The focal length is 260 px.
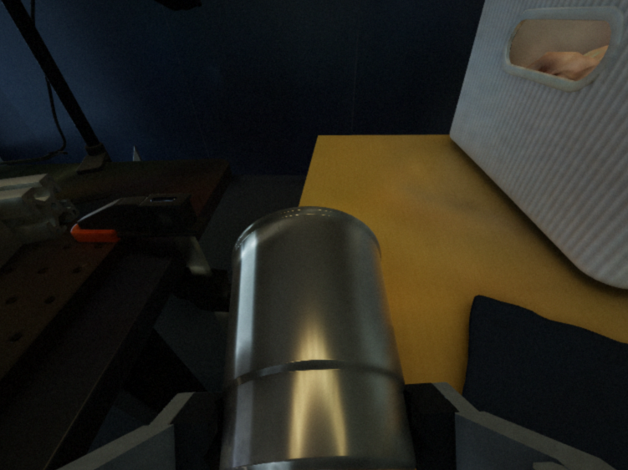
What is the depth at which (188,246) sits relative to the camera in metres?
0.205

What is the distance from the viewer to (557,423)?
0.105m

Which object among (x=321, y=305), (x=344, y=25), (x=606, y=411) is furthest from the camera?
(x=344, y=25)

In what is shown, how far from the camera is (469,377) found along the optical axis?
121mm

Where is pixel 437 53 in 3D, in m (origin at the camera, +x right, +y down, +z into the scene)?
(0.668, -0.970, 1.507)

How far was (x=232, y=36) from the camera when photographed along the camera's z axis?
1546 mm

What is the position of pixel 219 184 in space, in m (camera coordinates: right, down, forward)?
(-0.111, -0.055, 0.304)

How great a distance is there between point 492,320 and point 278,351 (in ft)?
0.452

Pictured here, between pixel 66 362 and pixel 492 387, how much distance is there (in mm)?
223

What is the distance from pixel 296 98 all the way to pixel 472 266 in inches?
69.74

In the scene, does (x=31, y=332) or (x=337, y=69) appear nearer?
(x=31, y=332)

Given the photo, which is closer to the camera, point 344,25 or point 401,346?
point 401,346

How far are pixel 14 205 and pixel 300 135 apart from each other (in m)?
1.794

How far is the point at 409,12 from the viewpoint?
1.418m

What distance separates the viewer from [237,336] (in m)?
0.068

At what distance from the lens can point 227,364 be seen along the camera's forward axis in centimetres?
6.8

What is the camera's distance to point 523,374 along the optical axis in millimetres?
121

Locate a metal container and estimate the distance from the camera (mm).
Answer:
[305, 401], 51 mm
